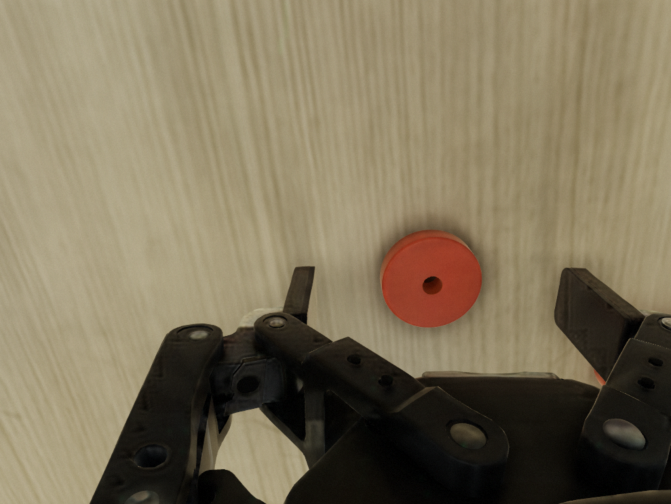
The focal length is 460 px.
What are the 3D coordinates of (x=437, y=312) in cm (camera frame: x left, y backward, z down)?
(-3.8, -17.2, 2.2)

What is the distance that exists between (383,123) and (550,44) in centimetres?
5.8

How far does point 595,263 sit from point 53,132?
20.2cm

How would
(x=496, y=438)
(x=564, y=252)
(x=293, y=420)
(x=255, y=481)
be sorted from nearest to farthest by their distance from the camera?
1. (x=496, y=438)
2. (x=293, y=420)
3. (x=564, y=252)
4. (x=255, y=481)

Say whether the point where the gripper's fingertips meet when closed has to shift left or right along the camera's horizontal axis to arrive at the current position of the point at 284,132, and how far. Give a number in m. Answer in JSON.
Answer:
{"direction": "left", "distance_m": 0.053}

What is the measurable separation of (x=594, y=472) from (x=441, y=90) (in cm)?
11.9

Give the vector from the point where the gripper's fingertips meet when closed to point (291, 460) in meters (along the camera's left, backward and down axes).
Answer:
(0.055, -0.038, 0.086)

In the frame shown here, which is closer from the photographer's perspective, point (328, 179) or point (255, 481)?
point (328, 179)

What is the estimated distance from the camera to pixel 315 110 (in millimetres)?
155

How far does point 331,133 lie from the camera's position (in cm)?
15.8

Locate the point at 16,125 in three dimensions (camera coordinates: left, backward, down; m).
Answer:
(0.108, -0.157, -0.043)

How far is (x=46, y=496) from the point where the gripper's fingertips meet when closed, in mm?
210

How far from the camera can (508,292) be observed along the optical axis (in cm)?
18.0

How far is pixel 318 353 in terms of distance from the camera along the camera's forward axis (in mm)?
96

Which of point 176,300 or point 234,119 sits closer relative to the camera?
point 234,119

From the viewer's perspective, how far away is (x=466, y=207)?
167mm

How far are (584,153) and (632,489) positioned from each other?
0.122 m

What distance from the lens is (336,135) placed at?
0.518 feet

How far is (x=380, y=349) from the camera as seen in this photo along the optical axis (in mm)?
190

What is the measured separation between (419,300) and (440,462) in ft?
0.331

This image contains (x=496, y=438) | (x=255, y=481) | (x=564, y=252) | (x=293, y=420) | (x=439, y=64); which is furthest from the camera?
(x=255, y=481)

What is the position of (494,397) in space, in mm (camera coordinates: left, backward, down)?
(-32, -93, 29)

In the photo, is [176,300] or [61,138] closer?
[61,138]

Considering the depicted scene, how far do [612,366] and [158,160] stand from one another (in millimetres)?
157

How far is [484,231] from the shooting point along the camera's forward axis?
171 millimetres

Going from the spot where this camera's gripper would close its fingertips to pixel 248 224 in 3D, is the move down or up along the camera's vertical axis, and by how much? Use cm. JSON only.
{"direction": "up", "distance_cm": 2.0}

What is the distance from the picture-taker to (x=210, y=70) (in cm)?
15.0
